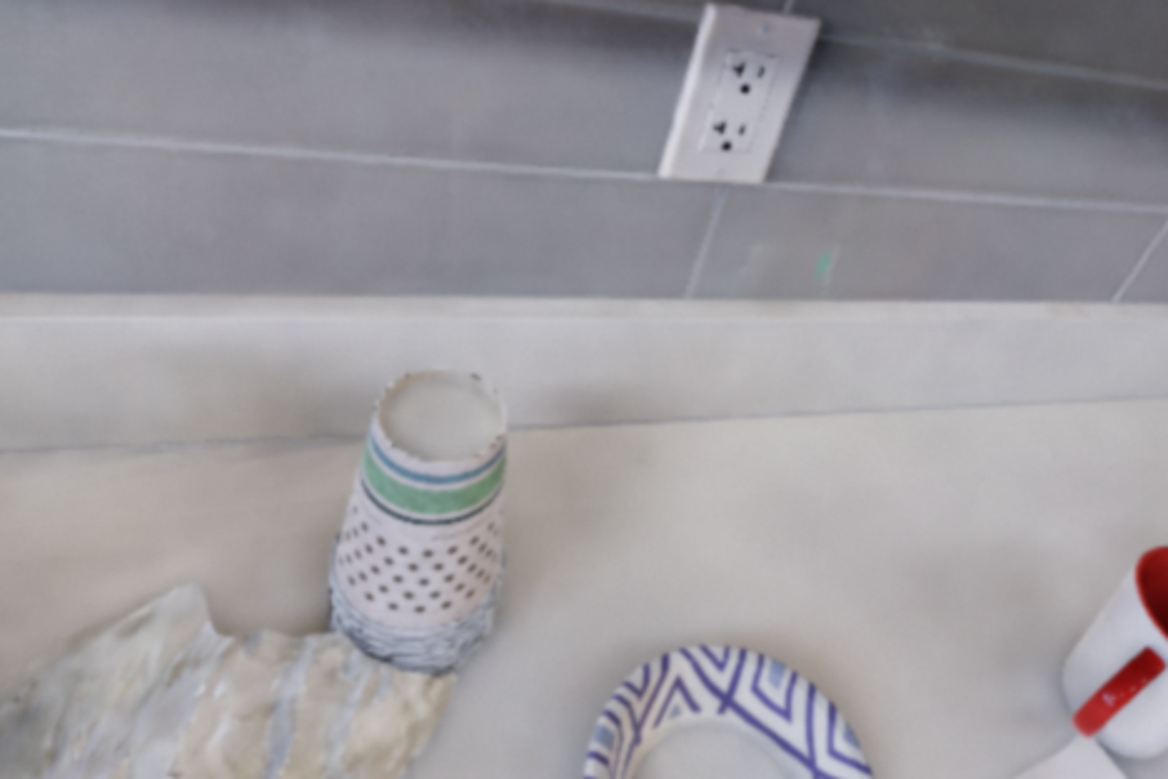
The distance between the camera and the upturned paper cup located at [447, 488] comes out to 41.4 centimetres.
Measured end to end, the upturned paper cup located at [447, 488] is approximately 13.2 centimetres.
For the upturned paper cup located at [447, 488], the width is 7.1 centimetres.
